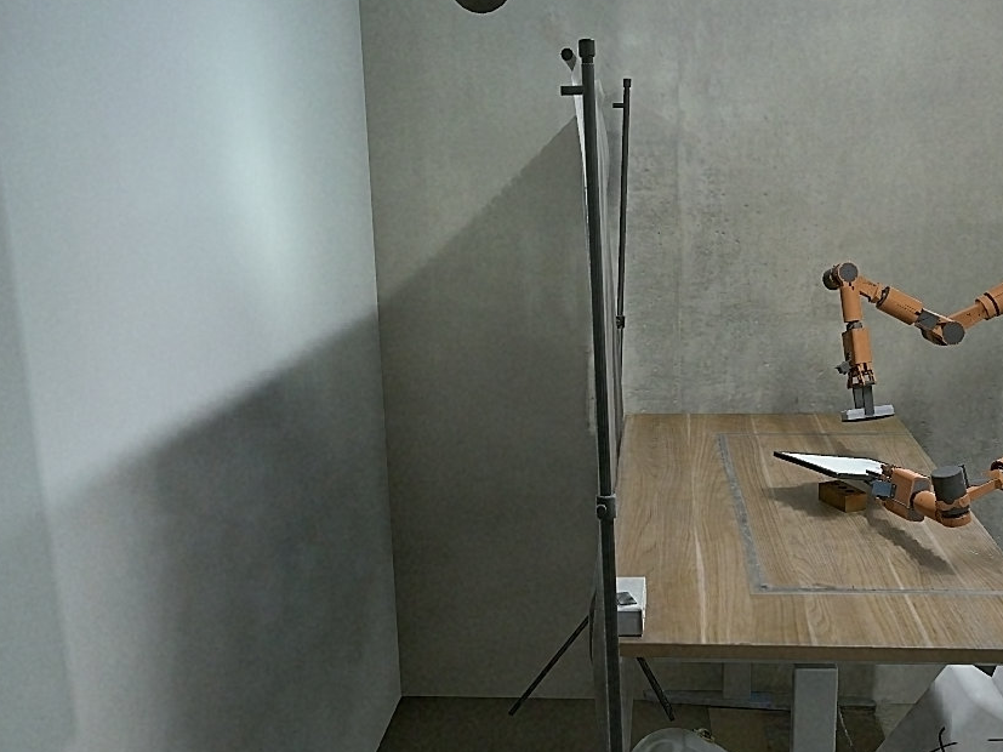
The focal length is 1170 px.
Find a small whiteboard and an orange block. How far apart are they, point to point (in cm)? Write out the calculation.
Small whiteboard: pixel (833, 467), depth ~ 239.2 cm
Orange block: pixel (848, 493), depth ~ 240.5 cm
Gap in the image plane ~ 6.2 cm
Depth gap = 240.5 - 239.2 = 1.3 cm
Distance = sqrt(gap in the image plane**2 + depth gap**2) = sqrt(6.2**2 + 1.3**2) = 6.3 cm
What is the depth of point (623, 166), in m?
3.016
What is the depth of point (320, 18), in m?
2.701
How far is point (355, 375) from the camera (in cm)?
300.5
